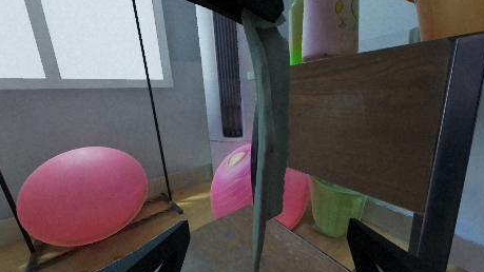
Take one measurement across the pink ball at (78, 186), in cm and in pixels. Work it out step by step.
Physical size: about 42.8 cm
Edges: (67, 151), (96, 241)
Size in pixels = sqrt((96 - 67)^2 + (241 - 151)^2) = 95 px
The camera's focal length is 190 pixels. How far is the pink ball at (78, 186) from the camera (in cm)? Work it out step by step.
Distance from the camera = focal length * physical size / size in pixels = 190 * 42.8 / 95 = 85.6 cm
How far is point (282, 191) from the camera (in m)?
0.207
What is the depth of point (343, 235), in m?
0.901
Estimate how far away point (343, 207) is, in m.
0.834
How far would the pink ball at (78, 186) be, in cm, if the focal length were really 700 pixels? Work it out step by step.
Distance from the camera = focal length * physical size / size in pixels = 700 * 42.8 / 95 = 315.4 cm
